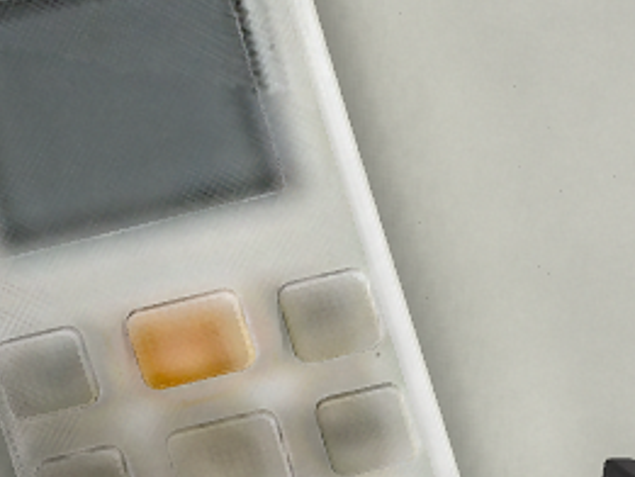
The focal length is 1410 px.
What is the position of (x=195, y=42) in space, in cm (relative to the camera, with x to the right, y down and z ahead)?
(-1.2, -1.9, 13.6)

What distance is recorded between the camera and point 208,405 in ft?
0.47

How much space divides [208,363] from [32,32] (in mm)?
37

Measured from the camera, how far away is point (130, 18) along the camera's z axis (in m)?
0.14

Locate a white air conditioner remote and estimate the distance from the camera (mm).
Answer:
(210, 278), 142 mm

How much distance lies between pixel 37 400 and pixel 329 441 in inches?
1.17

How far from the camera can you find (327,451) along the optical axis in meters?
0.14

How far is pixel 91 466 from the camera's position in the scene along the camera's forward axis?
5.70 inches

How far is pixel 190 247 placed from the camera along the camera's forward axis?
5.55 inches

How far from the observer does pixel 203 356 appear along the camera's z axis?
0.14 meters

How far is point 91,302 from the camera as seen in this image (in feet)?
0.47

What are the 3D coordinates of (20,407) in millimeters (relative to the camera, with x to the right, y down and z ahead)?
(-30, 17, 144)

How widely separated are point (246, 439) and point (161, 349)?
1.3cm

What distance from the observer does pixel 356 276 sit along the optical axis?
140mm
